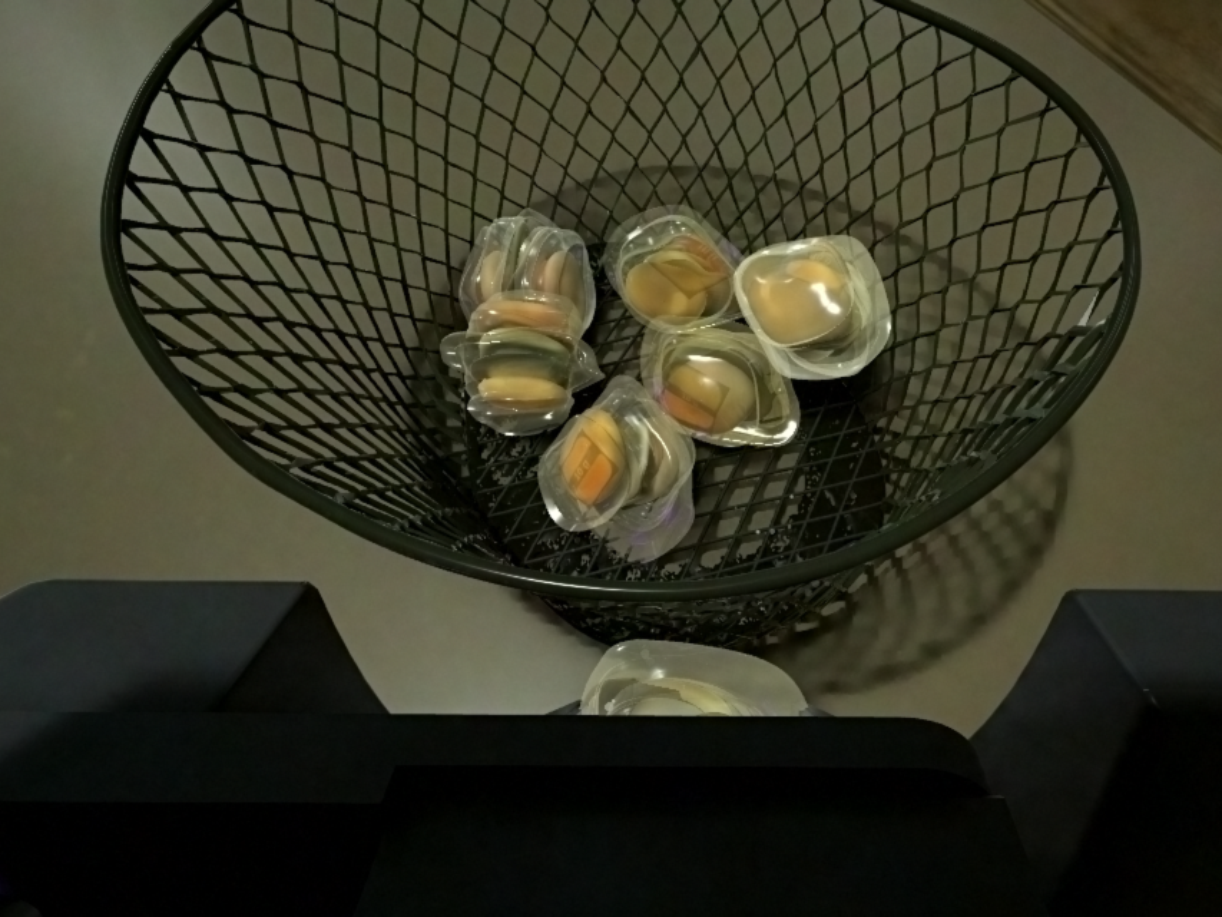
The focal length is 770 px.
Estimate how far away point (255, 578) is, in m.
0.219
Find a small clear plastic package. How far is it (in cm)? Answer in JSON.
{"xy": [651, 456], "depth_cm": 20.1}
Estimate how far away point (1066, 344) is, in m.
0.144
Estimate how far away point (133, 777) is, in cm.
3.6
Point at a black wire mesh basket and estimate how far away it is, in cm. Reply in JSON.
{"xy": [579, 595], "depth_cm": 10.5}
